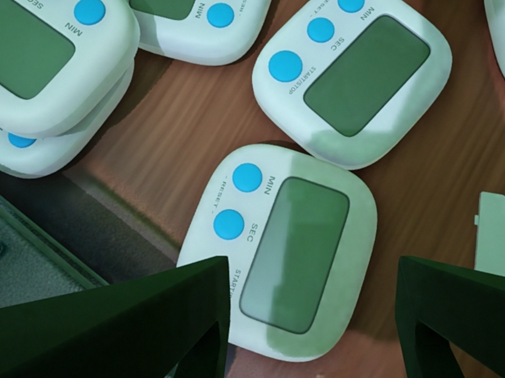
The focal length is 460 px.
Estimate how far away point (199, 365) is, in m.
0.078
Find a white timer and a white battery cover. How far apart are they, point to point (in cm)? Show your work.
White timer: pixel (285, 267), depth ~ 16.5 cm
White battery cover: pixel (497, 230), depth ~ 18.5 cm
Offset in the image plane ~ 8.5 cm
Depth offset = 18.5 - 16.5 = 2.0 cm
Distance = sqrt(offset in the image plane**2 + depth offset**2) = sqrt(8.5**2 + 2.0**2) = 8.7 cm
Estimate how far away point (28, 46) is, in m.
0.164
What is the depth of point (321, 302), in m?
0.161
